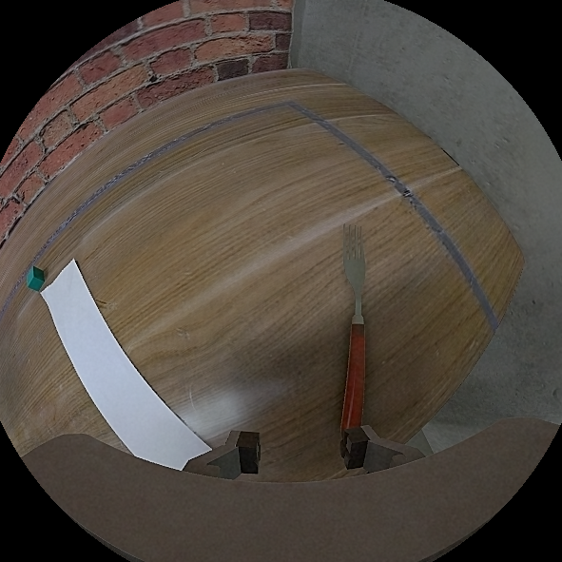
Q: What lateral correction lines the TCP up with the white paper strip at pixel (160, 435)?
A: left: 12.1 cm
Q: I'm trying to aim at the fork — tell me the sideways and up/down shift.
A: right: 4.9 cm and up: 0.4 cm
Q: Left of the end effector or right of it, where's the spot at pixel (247, 292)?
A: left
Q: to point at the spot at pixel (182, 352) how must the gripper move in left right and up down
A: left: 9.6 cm and up: 3.3 cm
Q: In this wrist-cam shot, should you move up or down to point straight at the spot at pixel (247, 292)?
A: up
Q: If the jaws kept going straight ahead, would they pass within 2.8 cm of the spot at pixel (299, 330)? (yes/no)
A: no
